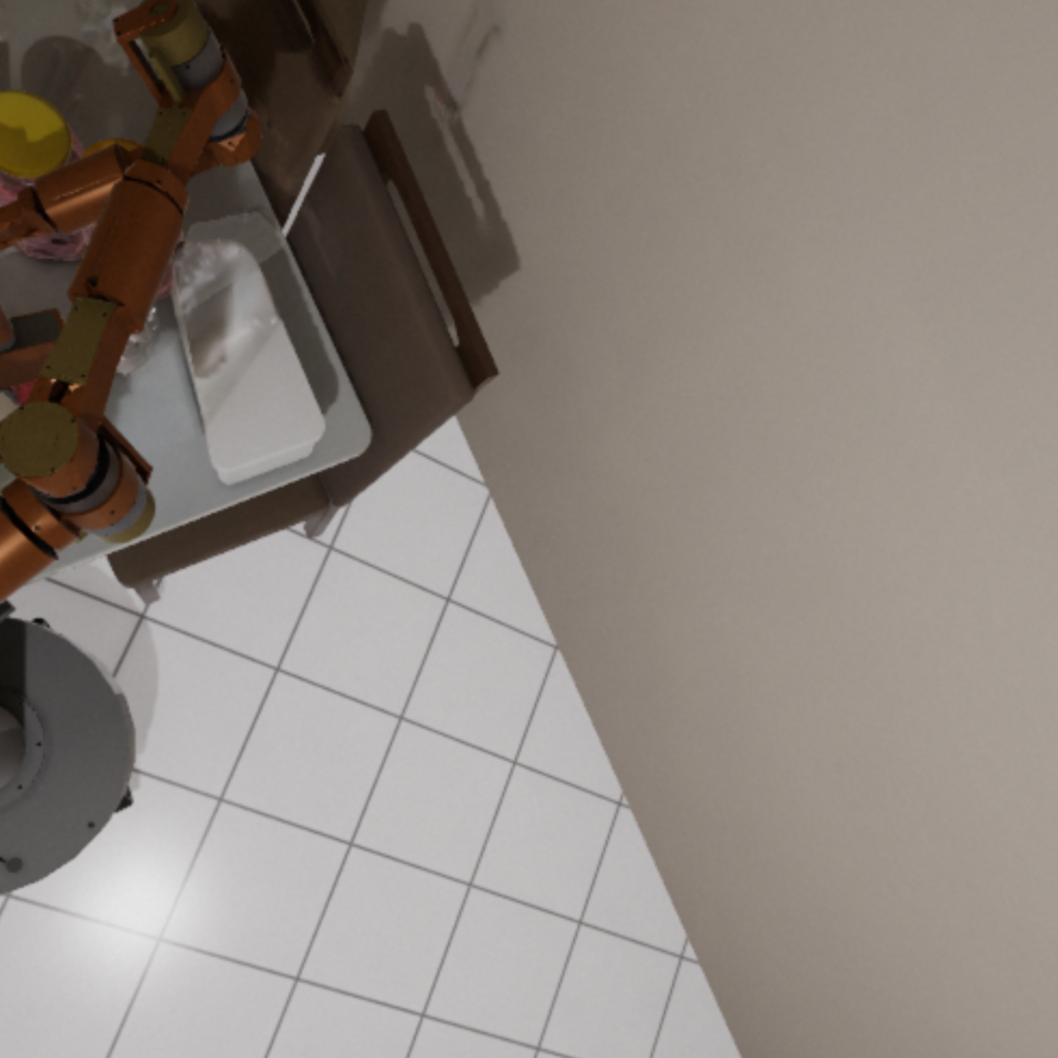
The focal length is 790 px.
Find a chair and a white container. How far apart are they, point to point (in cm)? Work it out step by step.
Chair: pixel (367, 328), depth ~ 128.0 cm
White container: pixel (212, 285), depth ~ 116.7 cm
Gap in the image plane ~ 21.6 cm
Depth gap = 128.0 - 116.7 = 11.3 cm
Total distance = sqrt(gap in the image plane**2 + depth gap**2) = sqrt(21.6**2 + 11.3**2) = 24.4 cm
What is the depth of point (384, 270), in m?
1.184
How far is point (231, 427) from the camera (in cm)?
116.4
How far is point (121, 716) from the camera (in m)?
1.595
